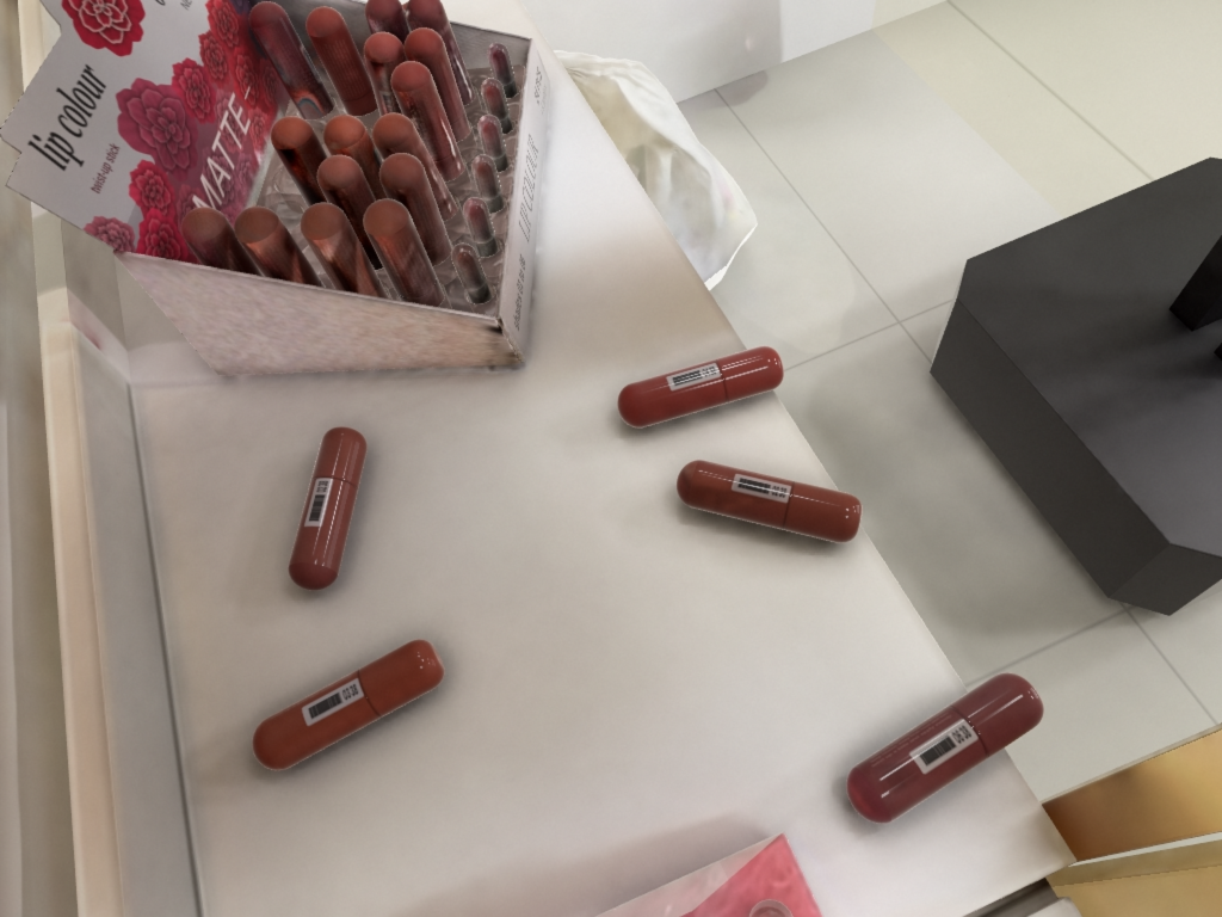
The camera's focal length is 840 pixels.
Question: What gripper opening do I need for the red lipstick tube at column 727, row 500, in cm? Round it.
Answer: 2 cm

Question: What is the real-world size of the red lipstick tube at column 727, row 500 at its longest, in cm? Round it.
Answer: 8 cm

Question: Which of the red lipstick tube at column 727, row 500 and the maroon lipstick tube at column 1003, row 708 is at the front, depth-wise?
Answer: the maroon lipstick tube

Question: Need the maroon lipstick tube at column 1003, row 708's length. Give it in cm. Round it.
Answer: 8 cm

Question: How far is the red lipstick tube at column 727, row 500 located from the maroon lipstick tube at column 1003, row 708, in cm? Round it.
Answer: 13 cm

